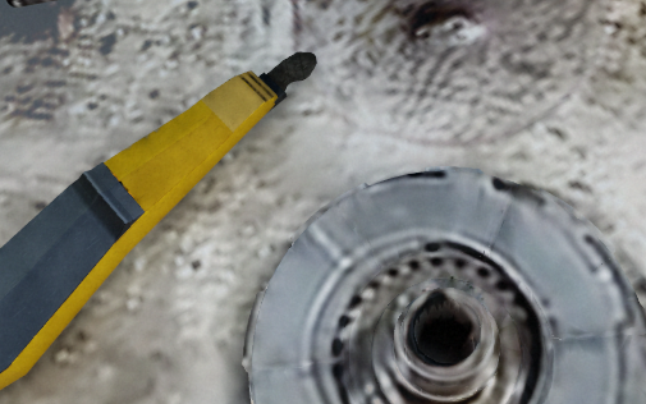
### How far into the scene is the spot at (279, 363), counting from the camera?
7.0 in

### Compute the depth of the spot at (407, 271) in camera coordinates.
7.4 in

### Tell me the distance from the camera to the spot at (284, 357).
7.0 in

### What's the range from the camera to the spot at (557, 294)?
6.8 in

